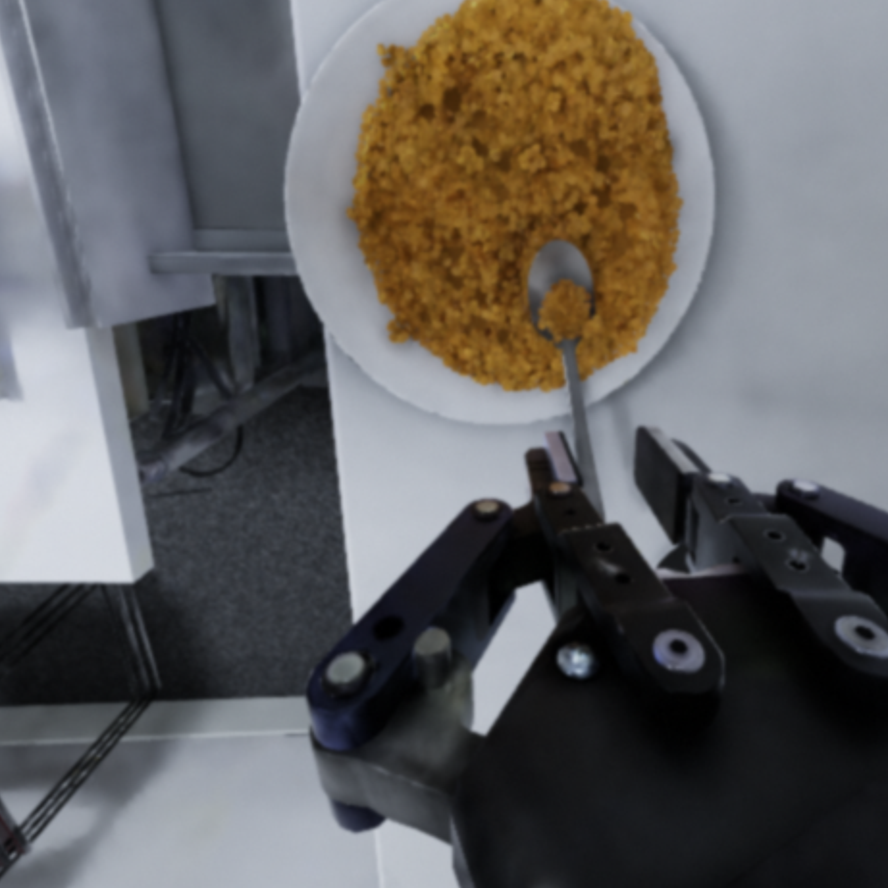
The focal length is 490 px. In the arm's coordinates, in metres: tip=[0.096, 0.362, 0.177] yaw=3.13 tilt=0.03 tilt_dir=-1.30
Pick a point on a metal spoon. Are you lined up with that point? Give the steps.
Metal spoon: pixel (574, 268)
Going straight down, the gripper lands at: (563, 389)
Gap right in the picture ≈ 0.006 m
Gap up in the picture ≈ 0.059 m
Picture right, in the arm's axes = (cos(yaw), sin(yaw)) = (cos(3.13), sin(3.13)) = (-1.000, 0.012)
Picture up, in the arm's axes = (-sin(yaw), cos(yaw)) = (-0.012, -1.000)
Move = gap right · picture right + gap up · picture up = 0.006 · (-1.000, 0.012) + 0.059 · (-0.012, -1.000) = (-0.007, -0.059) m
Goal = tip + move = (0.096, 0.362) + (-0.007, -0.059) = (0.089, 0.303) m
Distance to move = √((-0.007)² + (-0.059)²) = 0.059 m
Lined up (within 0.02 m)? 0.059 ≥ 0.02, so no
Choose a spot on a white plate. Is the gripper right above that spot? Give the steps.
White plate: pixel (349, 153)
Going straight down, the gripper lands at: (563, 389)
Gap right in the picture ≈ -0.091 m
Gap up in the picture ≈ 0.112 m
Picture right, in the arm's axes = (cos(yaw), sin(yaw)) = (cos(3.13), sin(3.13)) = (-1.000, 0.012)
Picture up, in the arm's axes = (-sin(yaw), cos(yaw)) = (-0.012, -1.000)
Move = gap right · picture right + gap up · picture up = -0.091 · (-1.000, 0.012) + 0.112 · (-0.012, -1.000) = (0.090, -0.113) m
Goal = tip + move = (0.096, 0.362) + (0.090, -0.113) = (0.186, 0.249) m
Distance to move = √(0.090² + (-0.113)²) = 0.144 m
Lined up (within 0.02 m)? 0.144 ≥ 0.02, so no
